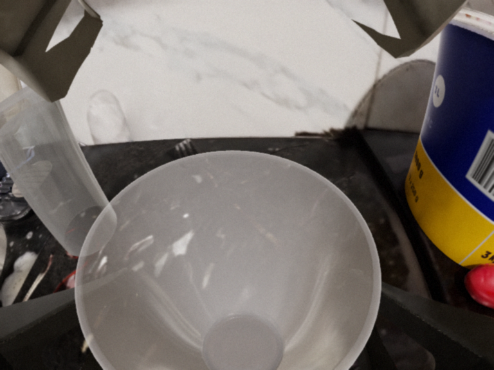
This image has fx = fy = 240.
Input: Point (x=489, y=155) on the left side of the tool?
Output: No
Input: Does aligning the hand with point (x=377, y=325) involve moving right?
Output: Yes
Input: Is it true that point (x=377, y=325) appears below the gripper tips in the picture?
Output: Yes.
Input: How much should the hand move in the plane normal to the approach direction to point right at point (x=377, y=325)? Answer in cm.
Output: Move the gripper 9.6 centimeters right and 7.0 centimeters down.
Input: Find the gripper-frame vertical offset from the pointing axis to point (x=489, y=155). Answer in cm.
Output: Move 5.6 centimeters up.
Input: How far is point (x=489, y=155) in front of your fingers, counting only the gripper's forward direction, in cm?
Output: Close to 2.4 centimeters.
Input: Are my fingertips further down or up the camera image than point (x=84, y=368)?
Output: In the camera image, the fingertips appear further up.
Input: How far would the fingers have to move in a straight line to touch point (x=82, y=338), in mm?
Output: About 146 millimeters from point (x=82, y=338).
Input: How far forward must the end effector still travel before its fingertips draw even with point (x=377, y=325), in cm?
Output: About 2.4 centimeters along the axis.
